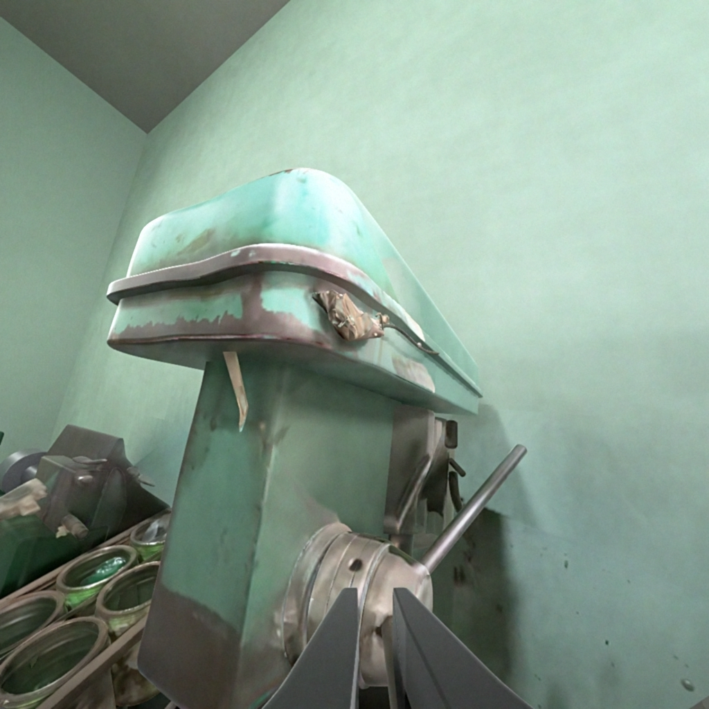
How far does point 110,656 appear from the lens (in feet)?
1.478

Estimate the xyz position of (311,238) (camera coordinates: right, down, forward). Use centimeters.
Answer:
(-1.8, -4.8, 13.0)

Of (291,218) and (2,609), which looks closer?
(291,218)

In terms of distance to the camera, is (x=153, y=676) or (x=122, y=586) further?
(x=122, y=586)

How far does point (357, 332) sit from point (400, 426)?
0.680 feet

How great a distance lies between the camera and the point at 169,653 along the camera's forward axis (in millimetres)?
155

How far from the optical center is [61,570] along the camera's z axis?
60.7 cm

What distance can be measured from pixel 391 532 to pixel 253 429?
0.641 feet

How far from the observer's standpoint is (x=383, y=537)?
0.290 meters

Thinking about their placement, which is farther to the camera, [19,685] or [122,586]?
[122,586]

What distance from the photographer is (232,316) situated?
0.130 metres

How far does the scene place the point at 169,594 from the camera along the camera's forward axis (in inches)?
6.53

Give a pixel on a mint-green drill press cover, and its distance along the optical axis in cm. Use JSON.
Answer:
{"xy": [307, 208], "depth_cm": 13.2}

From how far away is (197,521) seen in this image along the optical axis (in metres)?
0.170

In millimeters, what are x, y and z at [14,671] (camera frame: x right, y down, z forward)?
(-492, 460, 456)

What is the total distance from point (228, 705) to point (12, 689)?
63.1 centimetres

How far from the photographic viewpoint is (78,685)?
41.5 cm

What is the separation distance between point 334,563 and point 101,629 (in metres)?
0.580
